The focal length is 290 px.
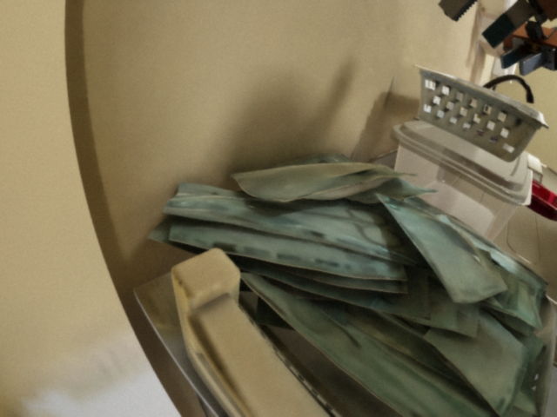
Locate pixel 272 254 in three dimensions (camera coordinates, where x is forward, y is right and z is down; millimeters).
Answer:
(159, -3, 26)

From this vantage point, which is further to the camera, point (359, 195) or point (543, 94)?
point (543, 94)

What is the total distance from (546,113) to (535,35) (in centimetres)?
167.9

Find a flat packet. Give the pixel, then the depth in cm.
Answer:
(467,274), 14.3 cm

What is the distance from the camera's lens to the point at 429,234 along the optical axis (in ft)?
0.54

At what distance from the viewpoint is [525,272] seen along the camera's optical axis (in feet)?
0.66

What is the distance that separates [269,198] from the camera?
0.17 metres

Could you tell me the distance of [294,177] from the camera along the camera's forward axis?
207 millimetres

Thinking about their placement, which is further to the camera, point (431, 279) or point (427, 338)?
point (431, 279)

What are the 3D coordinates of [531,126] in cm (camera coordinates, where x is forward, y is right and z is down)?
(23.1, 29.2, -9.5)

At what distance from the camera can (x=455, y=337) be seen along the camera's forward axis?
0.453 feet

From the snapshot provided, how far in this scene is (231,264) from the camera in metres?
0.14

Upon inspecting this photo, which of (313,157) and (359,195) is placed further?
(313,157)

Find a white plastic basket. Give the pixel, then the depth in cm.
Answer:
(520,115), 23.5 cm

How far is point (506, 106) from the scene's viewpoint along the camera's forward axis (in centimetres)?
24.6

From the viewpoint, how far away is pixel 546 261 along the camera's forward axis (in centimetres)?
34.9

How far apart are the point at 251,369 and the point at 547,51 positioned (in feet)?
1.80

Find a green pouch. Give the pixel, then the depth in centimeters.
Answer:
(313, 181), 19.5 centimeters

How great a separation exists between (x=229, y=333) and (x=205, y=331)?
1.0cm

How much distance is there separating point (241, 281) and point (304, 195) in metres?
0.07
